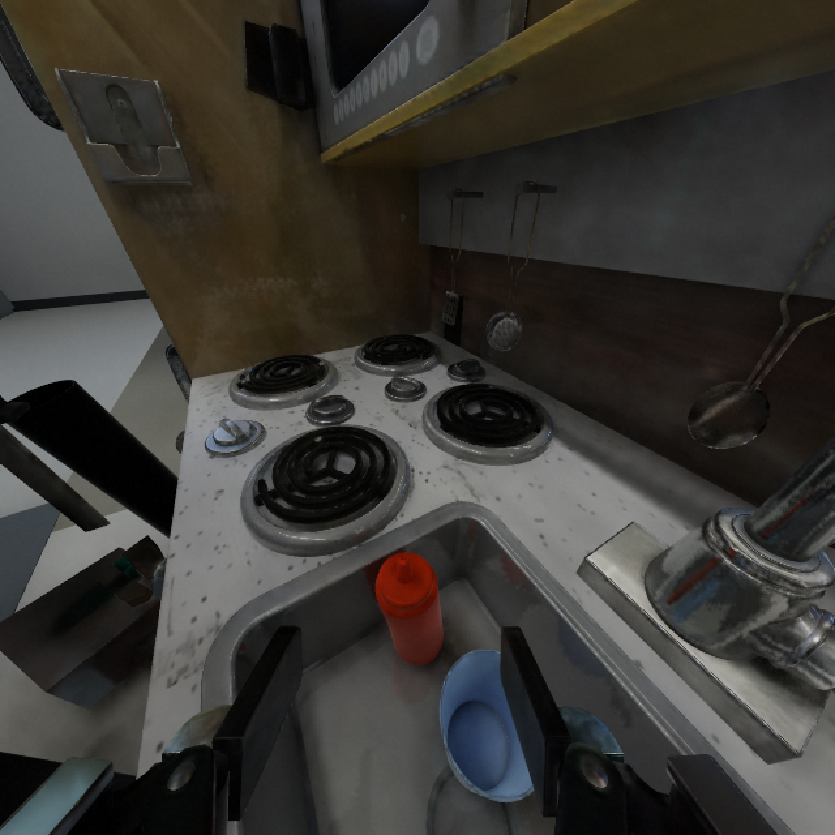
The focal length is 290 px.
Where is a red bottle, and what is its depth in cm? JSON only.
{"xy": [406, 576], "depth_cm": 15.0}
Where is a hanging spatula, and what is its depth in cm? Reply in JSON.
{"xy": [454, 296], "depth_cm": 37.2}
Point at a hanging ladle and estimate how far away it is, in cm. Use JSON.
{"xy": [722, 416], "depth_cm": 17.9}
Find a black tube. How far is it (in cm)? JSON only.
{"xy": [93, 453], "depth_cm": 58.3}
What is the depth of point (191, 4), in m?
0.26
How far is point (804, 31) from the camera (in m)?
0.10
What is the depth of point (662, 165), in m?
0.19
